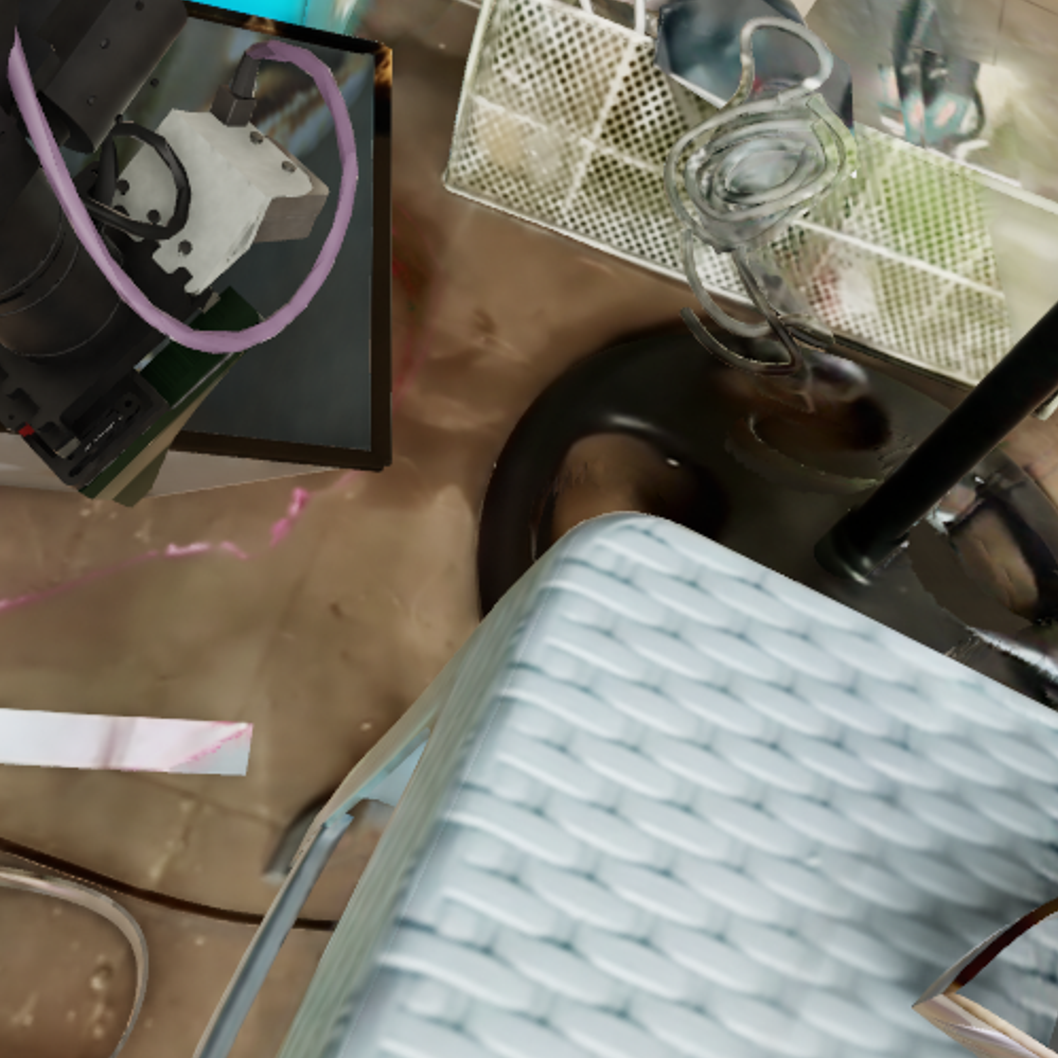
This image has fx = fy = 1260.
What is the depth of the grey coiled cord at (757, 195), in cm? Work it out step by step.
Physical span: about 23.2 cm
Edges: (733, 366), (783, 19)
Span in the image = sqrt((783 - 733)^2 + (366 - 19)^2) = 351 px
Depth = focal length * physical span / span in the image = 1260 * 23.2 / 351 = 83.3 cm
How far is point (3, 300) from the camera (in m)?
0.436
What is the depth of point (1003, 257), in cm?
100.0
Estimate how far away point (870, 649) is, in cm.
34.9
